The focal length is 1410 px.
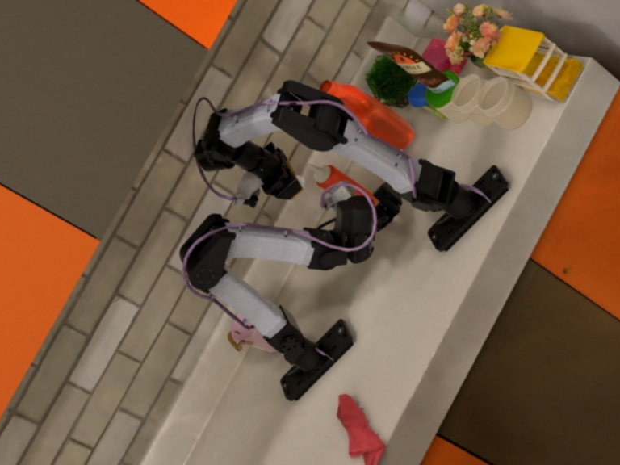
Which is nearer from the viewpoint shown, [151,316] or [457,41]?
[457,41]

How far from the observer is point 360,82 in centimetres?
322.0

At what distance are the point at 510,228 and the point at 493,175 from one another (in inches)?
4.54

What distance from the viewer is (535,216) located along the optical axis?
2792 mm

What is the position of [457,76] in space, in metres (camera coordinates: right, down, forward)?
(0.310, -0.329, 2.958)

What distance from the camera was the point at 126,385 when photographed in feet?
10.078

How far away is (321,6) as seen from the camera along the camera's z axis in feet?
10.304

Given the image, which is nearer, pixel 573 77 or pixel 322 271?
pixel 573 77

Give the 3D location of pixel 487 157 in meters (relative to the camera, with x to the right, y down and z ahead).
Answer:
(0.364, -0.153, 2.883)

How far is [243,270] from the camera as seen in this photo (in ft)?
10.395

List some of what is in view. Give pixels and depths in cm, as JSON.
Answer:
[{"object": "brown coffee pouch", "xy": [419, 67], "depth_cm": 290.1}]

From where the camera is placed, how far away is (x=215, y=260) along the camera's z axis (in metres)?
2.703

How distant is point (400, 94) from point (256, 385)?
724 millimetres

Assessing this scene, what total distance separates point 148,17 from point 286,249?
0.548 m

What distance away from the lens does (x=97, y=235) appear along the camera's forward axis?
8.280 ft

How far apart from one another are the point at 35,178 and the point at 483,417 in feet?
3.386

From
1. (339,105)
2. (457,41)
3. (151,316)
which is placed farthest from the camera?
(151,316)

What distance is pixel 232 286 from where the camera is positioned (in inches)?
109.19
